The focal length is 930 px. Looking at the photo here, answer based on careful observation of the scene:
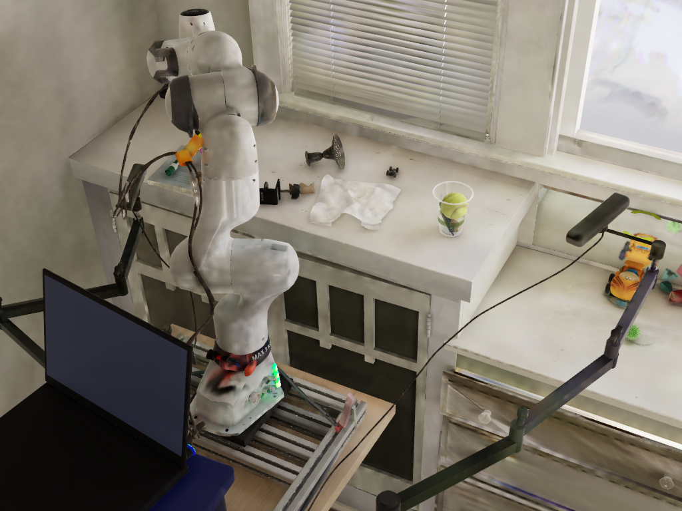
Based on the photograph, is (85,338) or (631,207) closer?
(85,338)

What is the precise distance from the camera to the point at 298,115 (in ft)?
8.592

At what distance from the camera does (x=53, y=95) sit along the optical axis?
2383mm

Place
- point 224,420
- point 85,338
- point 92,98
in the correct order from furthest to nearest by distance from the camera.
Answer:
point 92,98
point 224,420
point 85,338

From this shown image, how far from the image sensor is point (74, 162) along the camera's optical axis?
2.497m

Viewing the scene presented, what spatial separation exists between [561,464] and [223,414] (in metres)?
0.881

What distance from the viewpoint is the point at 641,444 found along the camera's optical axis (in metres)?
2.094

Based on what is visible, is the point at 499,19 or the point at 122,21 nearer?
the point at 499,19

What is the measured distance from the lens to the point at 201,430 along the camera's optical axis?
1.978m

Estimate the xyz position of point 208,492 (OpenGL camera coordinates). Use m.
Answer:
(-0.228, -0.408, -1.594)

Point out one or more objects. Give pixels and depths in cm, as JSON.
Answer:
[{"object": "dark metal candlestick", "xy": [331, 156], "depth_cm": 240.2}, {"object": "white crumpled paper", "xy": [359, 203], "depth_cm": 228.7}]

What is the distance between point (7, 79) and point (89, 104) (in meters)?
0.311

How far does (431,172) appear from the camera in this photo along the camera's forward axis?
2411 millimetres

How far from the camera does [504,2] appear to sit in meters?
2.137

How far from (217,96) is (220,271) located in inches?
13.21

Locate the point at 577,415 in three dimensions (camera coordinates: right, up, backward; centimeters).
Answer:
(55.2, -37.3, -216.1)

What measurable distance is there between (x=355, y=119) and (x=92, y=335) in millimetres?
1093

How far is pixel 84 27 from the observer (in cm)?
242.1
